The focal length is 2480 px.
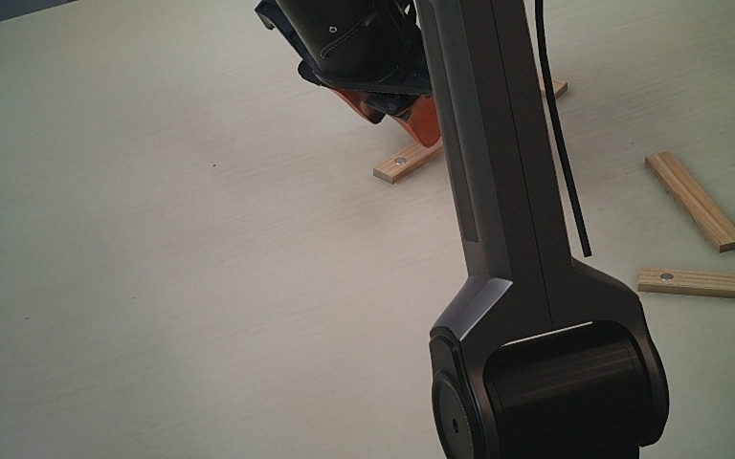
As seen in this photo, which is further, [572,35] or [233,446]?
[572,35]

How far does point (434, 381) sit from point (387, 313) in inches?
12.82

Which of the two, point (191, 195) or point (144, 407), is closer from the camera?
point (144, 407)

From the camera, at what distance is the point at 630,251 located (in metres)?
1.505

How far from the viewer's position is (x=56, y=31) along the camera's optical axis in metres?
1.755

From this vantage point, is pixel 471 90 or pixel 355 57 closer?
pixel 471 90

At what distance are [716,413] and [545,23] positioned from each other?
0.442 meters

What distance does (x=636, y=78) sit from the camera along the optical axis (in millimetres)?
1668

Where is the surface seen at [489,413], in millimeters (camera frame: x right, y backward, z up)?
(54, -1100, -82)

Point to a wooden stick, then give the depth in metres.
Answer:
[714, 287], 1.460 metres

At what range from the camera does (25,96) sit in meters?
1.684

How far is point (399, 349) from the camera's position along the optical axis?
1434 millimetres

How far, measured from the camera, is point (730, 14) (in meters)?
1.733

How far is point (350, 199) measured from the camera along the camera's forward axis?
1.564 meters

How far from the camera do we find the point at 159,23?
69.18 inches

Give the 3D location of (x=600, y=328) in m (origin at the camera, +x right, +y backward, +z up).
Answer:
(0.107, -1.138, -0.045)

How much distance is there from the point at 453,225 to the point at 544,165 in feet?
1.398

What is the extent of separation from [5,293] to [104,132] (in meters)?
0.183
